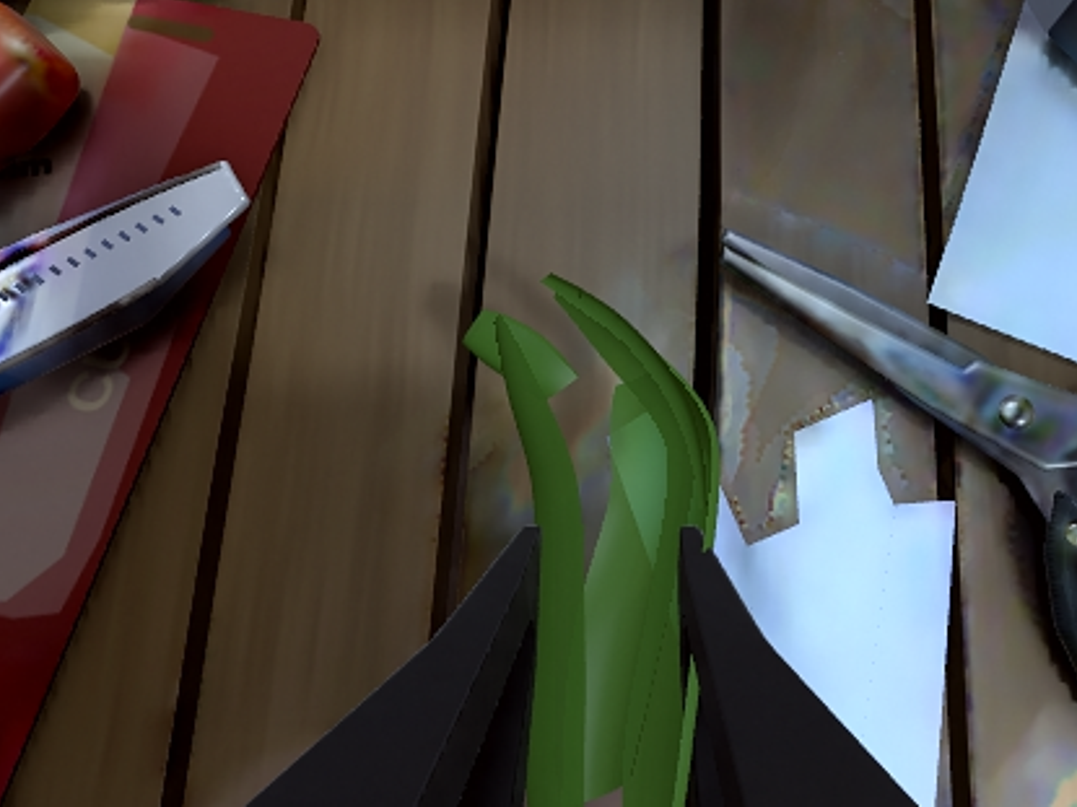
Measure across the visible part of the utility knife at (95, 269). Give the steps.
Physical span ≈ 2.6 cm
Edge pixels: (70, 220), (127, 331)
Apparent span = √((127 - 70)² + (331 - 220)²) = 125 px
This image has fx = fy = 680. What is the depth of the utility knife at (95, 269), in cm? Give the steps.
Depth = focal length · physical span / apparent span = 680 · 2.6 / 125 = 14.1 cm
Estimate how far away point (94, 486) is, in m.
0.144
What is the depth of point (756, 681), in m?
0.073
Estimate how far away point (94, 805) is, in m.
0.134
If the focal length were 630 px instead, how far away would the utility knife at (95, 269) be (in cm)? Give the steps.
Depth = focal length · physical span / apparent span = 630 · 2.6 / 125 = 13.1 cm
